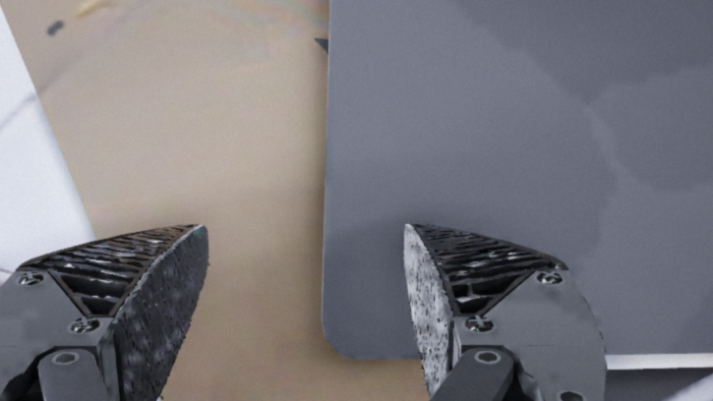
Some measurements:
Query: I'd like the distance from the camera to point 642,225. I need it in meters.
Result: Point 642,225 sits about 0.243 m away.
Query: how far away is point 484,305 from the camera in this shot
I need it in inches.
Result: Depth: 5.7 in.
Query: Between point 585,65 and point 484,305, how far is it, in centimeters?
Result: About 11.4 cm, straight-line.
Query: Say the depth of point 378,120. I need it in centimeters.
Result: It's 22.6 cm away.
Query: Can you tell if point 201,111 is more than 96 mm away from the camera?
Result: Yep.
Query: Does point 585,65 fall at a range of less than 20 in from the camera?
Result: Yep.
